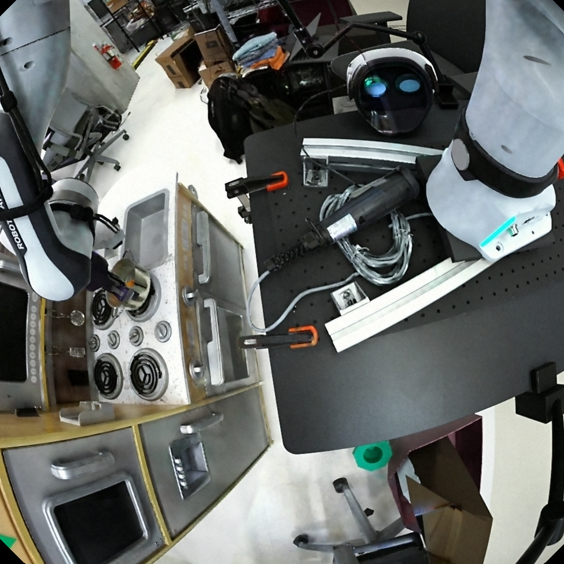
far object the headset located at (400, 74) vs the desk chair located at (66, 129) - the desk chair
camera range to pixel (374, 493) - 0.830 m
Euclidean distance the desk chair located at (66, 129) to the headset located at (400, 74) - 2.027 m
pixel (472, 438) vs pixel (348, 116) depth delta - 0.191 m
